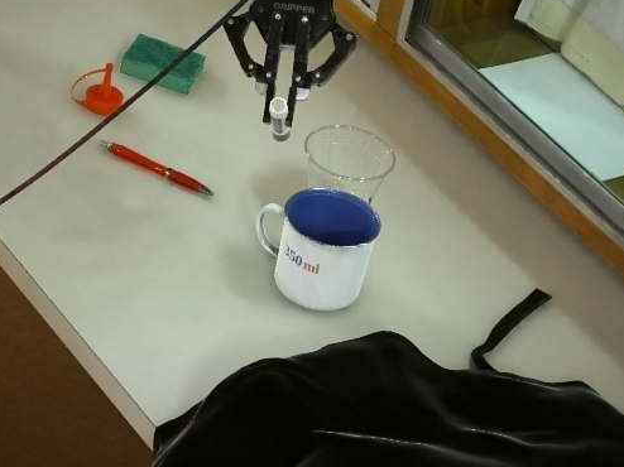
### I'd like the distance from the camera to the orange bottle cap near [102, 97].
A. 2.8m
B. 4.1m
A.

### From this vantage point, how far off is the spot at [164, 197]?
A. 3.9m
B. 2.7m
B.

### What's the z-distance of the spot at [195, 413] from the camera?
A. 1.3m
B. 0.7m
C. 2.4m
C.

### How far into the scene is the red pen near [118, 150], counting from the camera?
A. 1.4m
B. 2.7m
B.

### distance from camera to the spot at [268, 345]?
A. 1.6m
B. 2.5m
B.

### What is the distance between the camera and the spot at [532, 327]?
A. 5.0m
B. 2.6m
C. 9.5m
B.

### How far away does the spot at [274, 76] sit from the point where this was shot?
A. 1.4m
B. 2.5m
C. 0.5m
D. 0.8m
B.

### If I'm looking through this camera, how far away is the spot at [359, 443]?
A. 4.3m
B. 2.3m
B.

